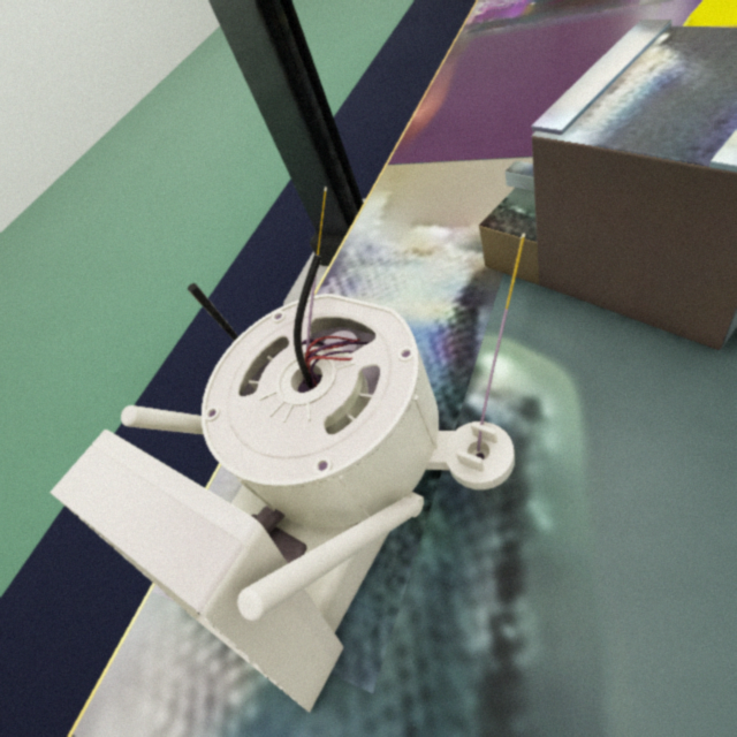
**Question:** Can you tell if the point at 529,479 is closer to the camera than the point at 420,341?
**Answer:** Yes.

**Question:** Can you tell if the point at 683,715 is closer to the camera than the point at 689,242?
**Answer:** Yes.

**Question:** Can you tell if the point at 52,716 is closer to the camera than the point at 270,669?
**Answer:** No.

**Question:** What's the camera's distance to the point at 385,221? No need to be exact. Don't use digits.
**Answer:** Forty-nine centimetres.

